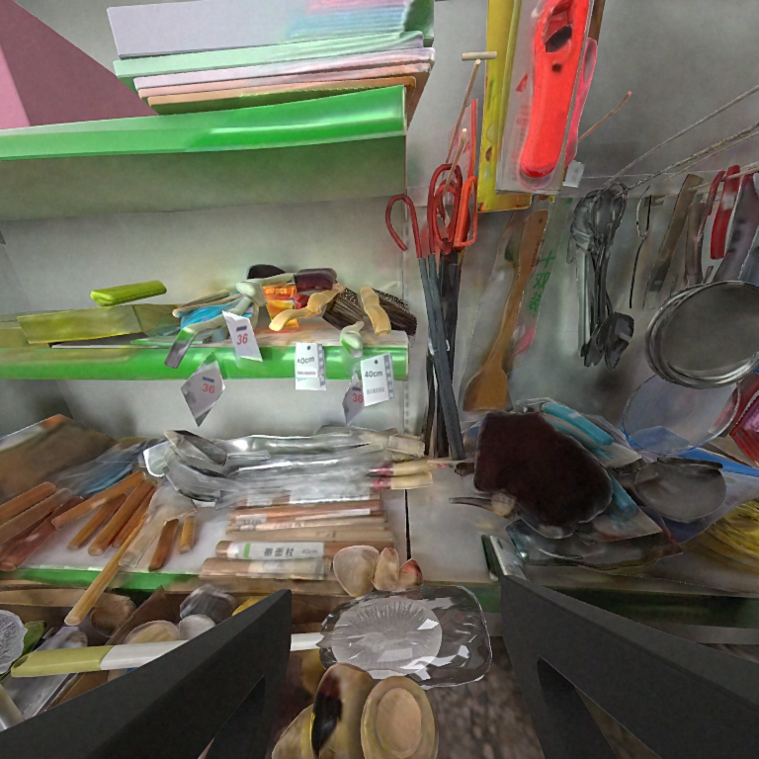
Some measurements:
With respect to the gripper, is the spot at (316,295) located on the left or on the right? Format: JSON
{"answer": "left"}
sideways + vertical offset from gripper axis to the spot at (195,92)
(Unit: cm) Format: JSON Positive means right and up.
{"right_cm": -19.0, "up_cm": 35.5}
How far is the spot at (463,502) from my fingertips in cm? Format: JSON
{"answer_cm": 44.9}
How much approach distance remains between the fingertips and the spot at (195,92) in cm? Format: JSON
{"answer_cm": 19.3}
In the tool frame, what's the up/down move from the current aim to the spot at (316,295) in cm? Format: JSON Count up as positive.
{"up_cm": 17.3}
